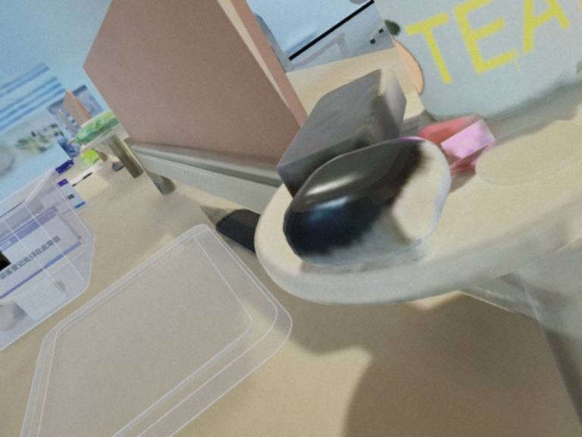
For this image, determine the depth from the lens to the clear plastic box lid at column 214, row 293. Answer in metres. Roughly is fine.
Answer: 0.55 m
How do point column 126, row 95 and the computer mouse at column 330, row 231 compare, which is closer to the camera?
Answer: The computer mouse at column 330, row 231
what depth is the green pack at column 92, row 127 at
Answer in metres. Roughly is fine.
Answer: 1.36 m
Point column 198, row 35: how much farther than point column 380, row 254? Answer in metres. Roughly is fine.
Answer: 0.19 m
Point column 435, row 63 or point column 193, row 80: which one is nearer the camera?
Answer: Point column 435, row 63
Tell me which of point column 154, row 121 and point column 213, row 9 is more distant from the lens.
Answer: Point column 154, row 121
